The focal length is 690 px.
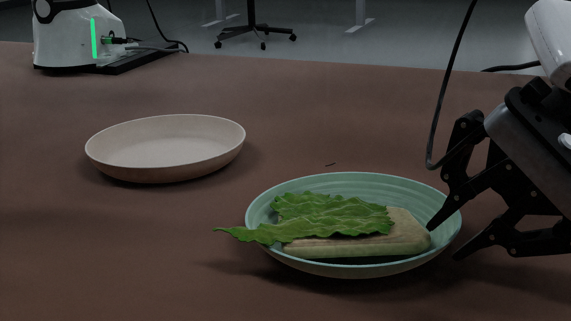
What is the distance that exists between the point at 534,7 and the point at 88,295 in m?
0.41

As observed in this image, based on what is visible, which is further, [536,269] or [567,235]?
[536,269]

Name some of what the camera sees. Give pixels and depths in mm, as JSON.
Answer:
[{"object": "green lettuce leaf", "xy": [356, 220], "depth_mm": 615}, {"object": "beige dish", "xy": [149, 137], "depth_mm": 936}]

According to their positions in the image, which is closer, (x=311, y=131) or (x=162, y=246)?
(x=162, y=246)

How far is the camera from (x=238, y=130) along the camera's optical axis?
894 millimetres

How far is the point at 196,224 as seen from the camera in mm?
698

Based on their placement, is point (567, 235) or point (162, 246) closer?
point (567, 235)

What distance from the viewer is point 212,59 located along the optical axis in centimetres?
140.6

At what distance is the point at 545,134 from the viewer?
41.7 cm

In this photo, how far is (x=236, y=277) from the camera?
1.963ft

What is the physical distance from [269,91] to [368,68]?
225mm

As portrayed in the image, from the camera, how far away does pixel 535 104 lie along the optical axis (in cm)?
42.5

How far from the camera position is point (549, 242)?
0.52 meters

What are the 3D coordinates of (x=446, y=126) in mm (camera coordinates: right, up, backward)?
(224, 47, -955)

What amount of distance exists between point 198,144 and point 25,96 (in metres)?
0.45

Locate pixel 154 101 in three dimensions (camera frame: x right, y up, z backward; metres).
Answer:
(-0.215, 0.097, -1.128)

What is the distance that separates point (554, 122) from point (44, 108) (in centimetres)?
88.6

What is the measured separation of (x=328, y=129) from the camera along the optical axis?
963 mm
